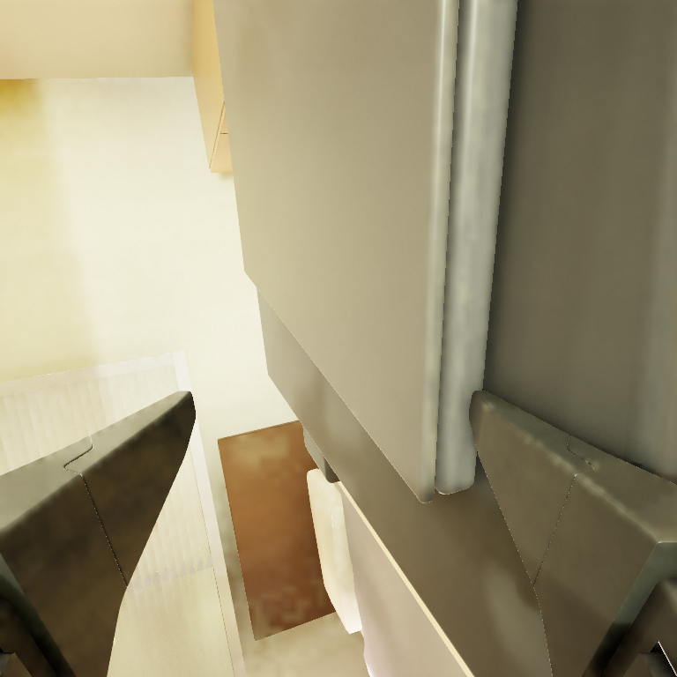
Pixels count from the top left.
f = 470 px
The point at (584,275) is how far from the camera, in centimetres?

~10.6 centimetres

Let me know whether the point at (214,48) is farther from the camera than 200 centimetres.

no

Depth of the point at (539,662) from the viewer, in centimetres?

~14.8 centimetres

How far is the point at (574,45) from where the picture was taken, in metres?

~0.099 metres

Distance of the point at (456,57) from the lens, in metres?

~0.108 metres

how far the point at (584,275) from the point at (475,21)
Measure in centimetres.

~6.3 centimetres

